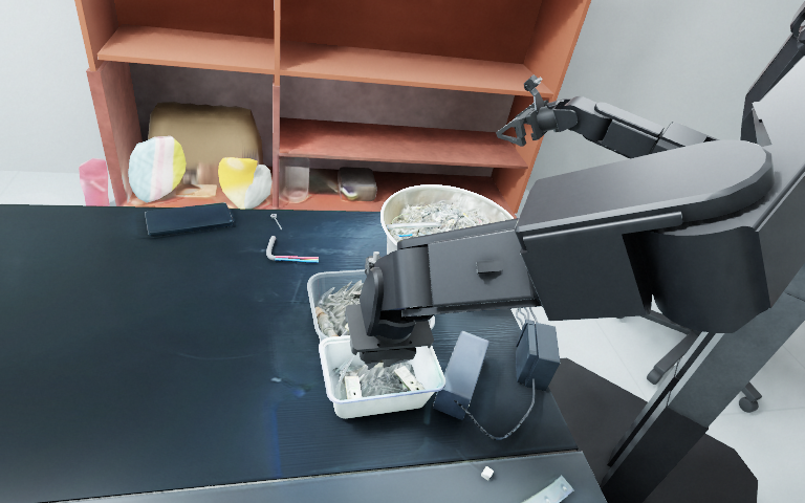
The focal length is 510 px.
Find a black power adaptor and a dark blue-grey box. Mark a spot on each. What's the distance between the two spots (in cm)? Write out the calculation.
Black power adaptor: pixel (536, 337), depth ≈ 81.2 cm
Dark blue-grey box: pixel (461, 369), depth ≈ 76.0 cm
Offset across the image ≈ 13.0 cm
Depth offset = 81.2 - 76.0 = 5.2 cm
Distance = √(offset across the image² + depth offset²) = √(13.0² + 5.2²) = 14.0 cm
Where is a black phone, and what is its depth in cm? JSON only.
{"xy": [170, 218], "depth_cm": 99.9}
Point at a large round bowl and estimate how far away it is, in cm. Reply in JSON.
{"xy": [401, 197], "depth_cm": 103.4}
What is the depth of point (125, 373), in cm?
72.5
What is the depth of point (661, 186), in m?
0.347
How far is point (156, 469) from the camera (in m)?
0.626
